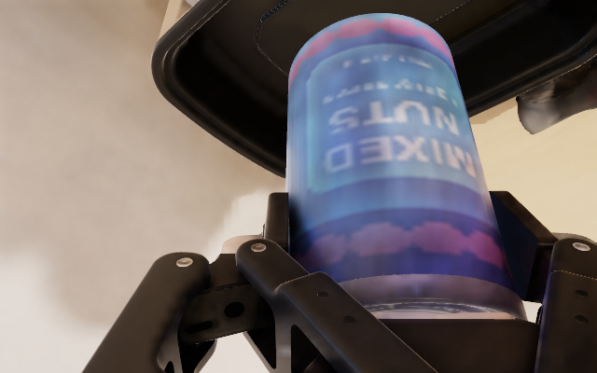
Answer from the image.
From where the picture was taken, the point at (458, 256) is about 0.119 m away.
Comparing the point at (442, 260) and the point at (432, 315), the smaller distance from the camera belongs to the point at (432, 315).
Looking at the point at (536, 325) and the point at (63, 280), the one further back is the point at (63, 280).
